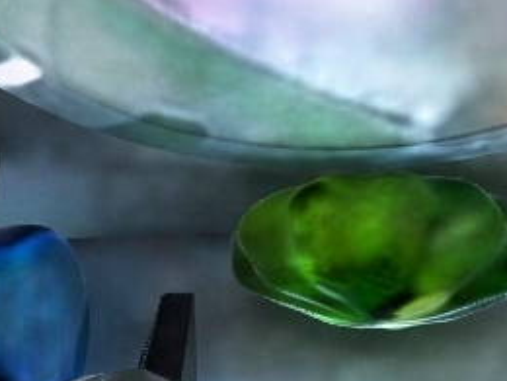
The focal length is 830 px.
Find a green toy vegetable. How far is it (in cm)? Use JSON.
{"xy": [373, 266], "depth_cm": 18.6}
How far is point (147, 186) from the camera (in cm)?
22.2
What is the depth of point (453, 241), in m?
0.18
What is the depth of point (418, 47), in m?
0.19
